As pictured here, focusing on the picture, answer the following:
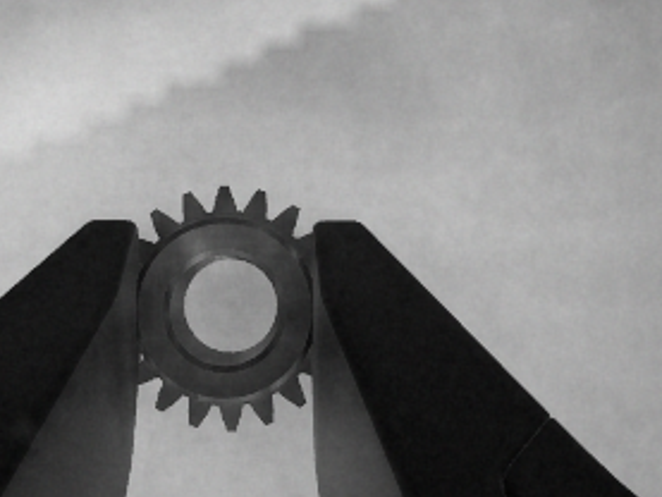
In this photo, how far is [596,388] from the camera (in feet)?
0.493

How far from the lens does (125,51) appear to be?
14.9 cm

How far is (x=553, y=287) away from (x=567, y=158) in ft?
0.052

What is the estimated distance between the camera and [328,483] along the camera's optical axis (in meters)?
0.093

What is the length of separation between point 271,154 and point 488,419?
0.264 feet

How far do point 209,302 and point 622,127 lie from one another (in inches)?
2.16

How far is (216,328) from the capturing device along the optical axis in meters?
0.148

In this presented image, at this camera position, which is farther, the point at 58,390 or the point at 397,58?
the point at 397,58

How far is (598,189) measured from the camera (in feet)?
0.496

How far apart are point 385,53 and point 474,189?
0.065 ft

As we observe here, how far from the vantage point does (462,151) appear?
15.1cm

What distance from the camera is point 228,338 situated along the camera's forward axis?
148 millimetres

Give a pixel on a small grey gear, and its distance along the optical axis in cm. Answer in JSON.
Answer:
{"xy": [278, 244], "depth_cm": 10.3}

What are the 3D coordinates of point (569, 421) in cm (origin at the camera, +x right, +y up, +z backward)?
(2.9, -2.1, -15.0)

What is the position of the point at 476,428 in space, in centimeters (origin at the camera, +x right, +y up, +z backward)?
(0.8, -1.1, -7.3)

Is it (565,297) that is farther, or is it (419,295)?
(565,297)

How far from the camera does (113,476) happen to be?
93mm
